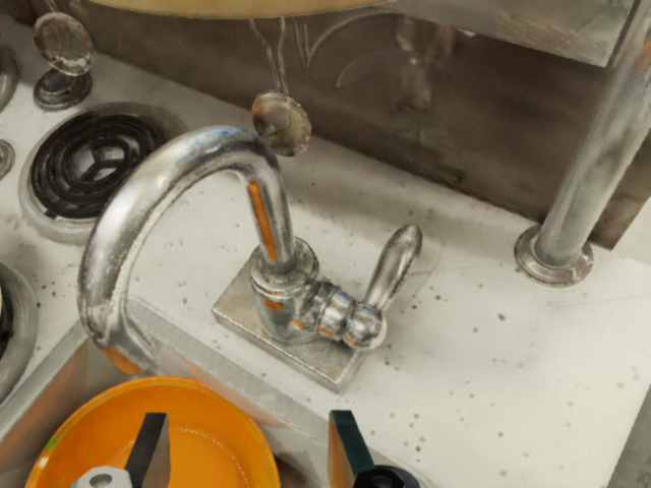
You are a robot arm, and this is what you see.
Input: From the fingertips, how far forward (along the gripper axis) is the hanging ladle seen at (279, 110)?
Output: 18.1 centimeters.
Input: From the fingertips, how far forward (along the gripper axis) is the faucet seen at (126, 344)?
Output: 3.4 centimeters.
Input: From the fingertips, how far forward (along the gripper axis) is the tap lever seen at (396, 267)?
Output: 13.5 centimeters.
